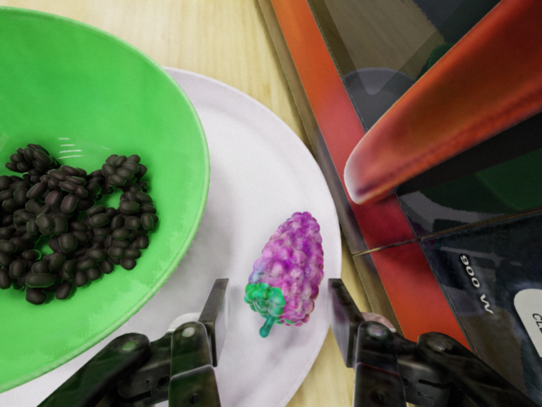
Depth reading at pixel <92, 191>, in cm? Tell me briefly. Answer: The estimated depth of pixel <92, 191> from the camera is 14.2 centimeters.
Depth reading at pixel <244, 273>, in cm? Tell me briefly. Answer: The estimated depth of pixel <244, 273> from the camera is 16.5 centimeters.
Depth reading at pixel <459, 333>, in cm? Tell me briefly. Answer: The estimated depth of pixel <459, 333> from the camera is 11.0 centimeters.
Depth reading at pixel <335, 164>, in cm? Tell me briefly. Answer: The estimated depth of pixel <335, 164> from the camera is 16.9 centimeters.
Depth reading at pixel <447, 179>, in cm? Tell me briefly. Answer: The estimated depth of pixel <447, 179> from the camera is 10.3 centimeters.
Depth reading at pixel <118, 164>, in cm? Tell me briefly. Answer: The estimated depth of pixel <118, 164> from the camera is 14.5 centimeters.
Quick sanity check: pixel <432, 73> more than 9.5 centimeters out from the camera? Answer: no
